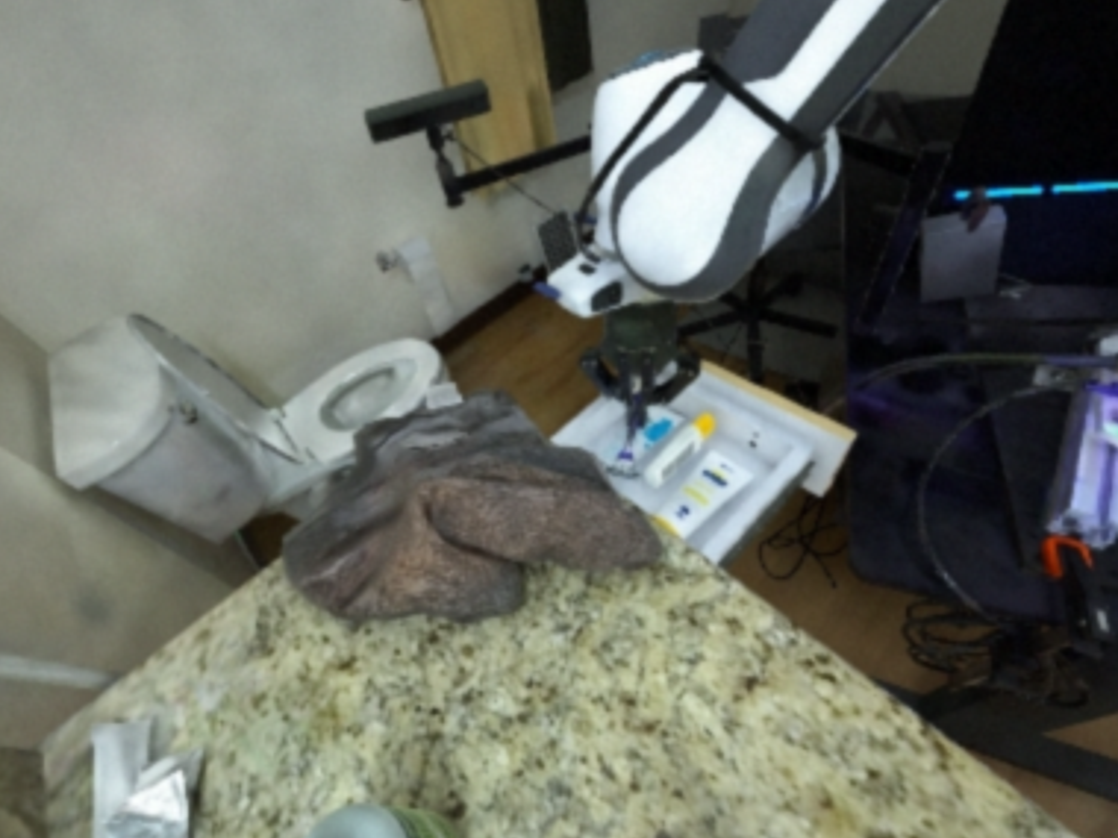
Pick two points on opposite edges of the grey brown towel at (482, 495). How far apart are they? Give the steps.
Actual size ≈ 31.8 cm
Edges: (285, 565), (597, 456)
Apparent size = √((597 − 285)² + (565 − 456)²) = 330 px
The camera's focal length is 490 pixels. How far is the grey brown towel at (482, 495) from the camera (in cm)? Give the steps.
Depth = focal length × actual size / apparent size = 490 × 31.8 / 330 = 47.2 cm
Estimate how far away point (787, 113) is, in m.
0.230
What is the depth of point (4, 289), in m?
1.090
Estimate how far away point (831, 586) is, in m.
1.149
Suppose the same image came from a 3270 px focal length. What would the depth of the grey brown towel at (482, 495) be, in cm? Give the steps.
Depth = focal length × actual size / apparent size = 3270 × 31.8 / 330 = 315.1 cm
